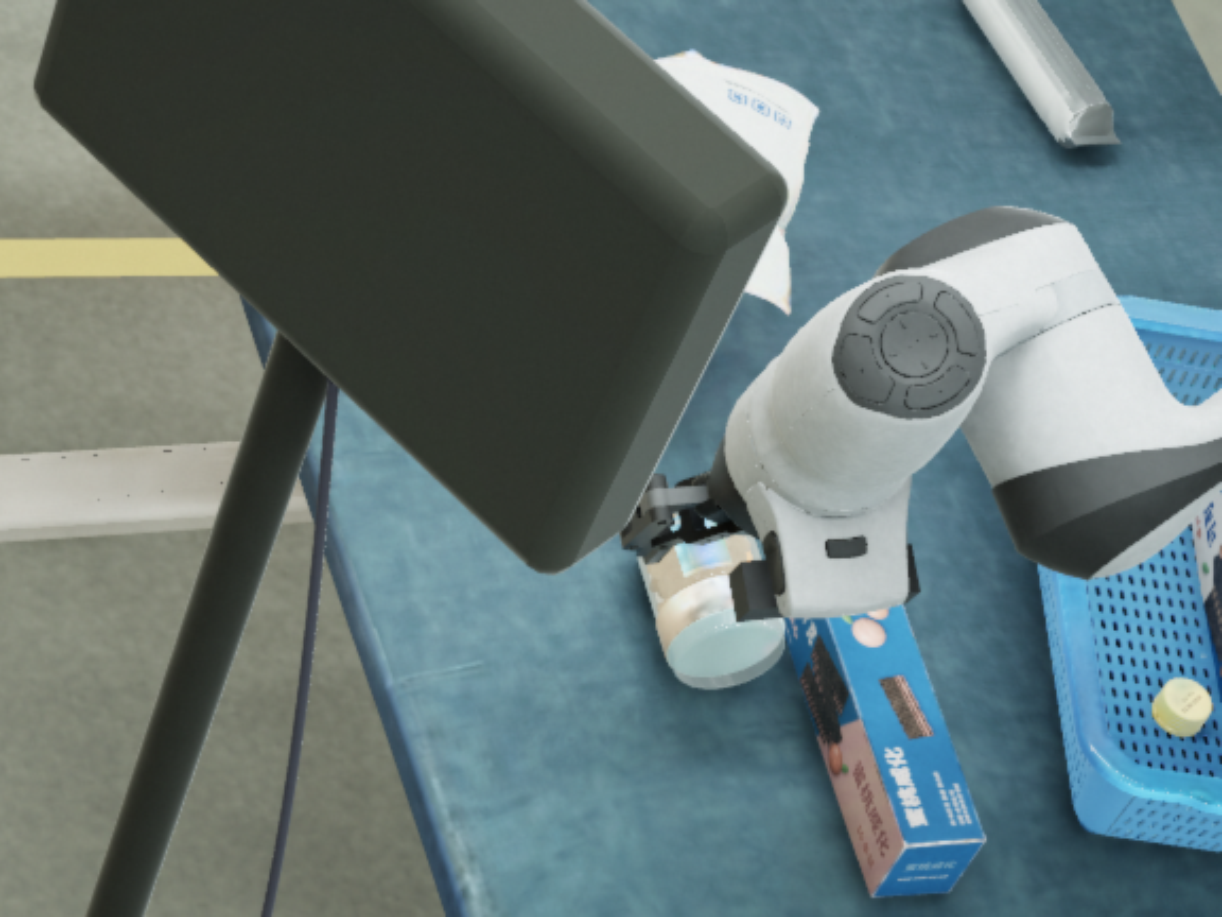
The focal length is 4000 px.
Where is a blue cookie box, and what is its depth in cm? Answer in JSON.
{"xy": [902, 775], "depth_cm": 214.5}
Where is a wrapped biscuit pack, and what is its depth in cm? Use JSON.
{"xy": [1027, 54], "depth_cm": 257.0}
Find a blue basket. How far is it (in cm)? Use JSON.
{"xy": [1127, 788], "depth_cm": 211.8}
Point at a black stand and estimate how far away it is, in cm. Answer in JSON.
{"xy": [423, 162], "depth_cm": 106.2}
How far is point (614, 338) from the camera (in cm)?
104.1
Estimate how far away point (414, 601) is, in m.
2.200
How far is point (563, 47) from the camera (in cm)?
102.9
